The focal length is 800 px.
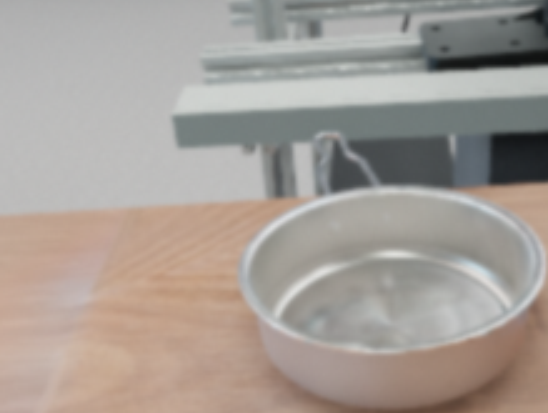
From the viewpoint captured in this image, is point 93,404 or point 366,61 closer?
point 93,404

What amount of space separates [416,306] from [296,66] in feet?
0.895

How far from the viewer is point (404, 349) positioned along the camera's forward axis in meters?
0.216

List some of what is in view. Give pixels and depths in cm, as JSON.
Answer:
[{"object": "silver metal vessel", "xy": [371, 329], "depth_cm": 27.2}]

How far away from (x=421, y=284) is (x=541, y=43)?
0.750ft

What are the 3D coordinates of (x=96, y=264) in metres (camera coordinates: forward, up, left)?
(0.334, -0.024, 0.074)

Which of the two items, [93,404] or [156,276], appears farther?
[156,276]

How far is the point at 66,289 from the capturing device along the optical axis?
319 mm

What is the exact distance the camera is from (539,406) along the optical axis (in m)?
0.232

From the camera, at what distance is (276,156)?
0.560m

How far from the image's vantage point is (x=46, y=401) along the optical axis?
259 millimetres

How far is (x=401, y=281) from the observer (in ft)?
0.969

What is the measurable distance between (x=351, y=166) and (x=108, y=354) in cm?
53.0

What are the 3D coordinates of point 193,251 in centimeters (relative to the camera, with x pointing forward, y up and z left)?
(33.4, -1.9, 3.3)

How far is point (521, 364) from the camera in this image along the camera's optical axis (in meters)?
0.249

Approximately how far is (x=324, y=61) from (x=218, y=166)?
1391mm

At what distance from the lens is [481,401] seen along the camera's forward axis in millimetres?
236
